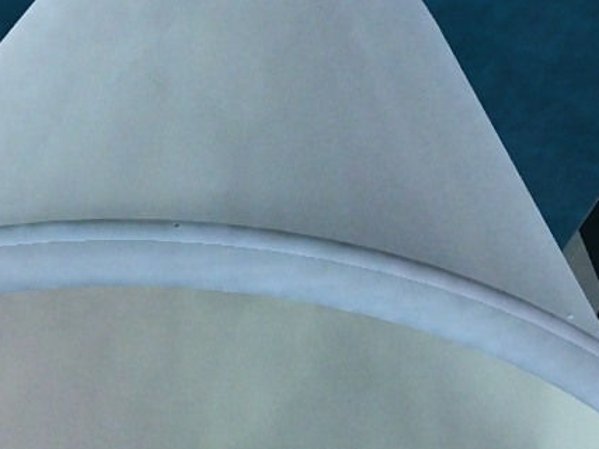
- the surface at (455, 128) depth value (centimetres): 6.9
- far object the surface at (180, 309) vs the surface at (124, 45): surface at (180, 309)
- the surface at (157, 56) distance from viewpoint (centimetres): 6.4
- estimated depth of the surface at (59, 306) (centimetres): 11.8
